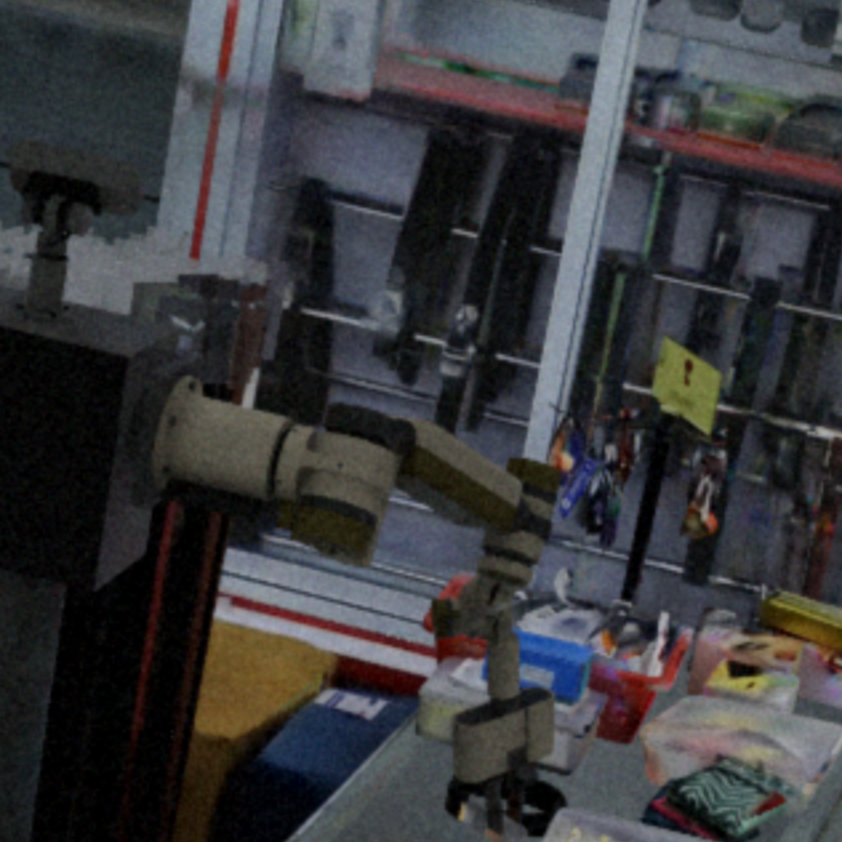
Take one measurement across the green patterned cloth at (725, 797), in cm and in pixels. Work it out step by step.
Physical size: about 12.7 cm
Edges: (684, 777), (769, 819)
Size in the image = sqrt((769 - 684)^2 + (819 - 777)^2) = 95 px
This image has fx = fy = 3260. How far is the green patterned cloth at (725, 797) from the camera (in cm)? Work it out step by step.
Depth = focal length * physical size / size in the image = 3260 * 12.7 / 95 = 435.8 cm
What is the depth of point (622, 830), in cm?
426.4
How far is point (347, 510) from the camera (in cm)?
347.5
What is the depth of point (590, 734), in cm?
463.8
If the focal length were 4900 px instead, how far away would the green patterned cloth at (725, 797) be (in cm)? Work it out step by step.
Depth = focal length * physical size / size in the image = 4900 * 12.7 / 95 = 655.1 cm
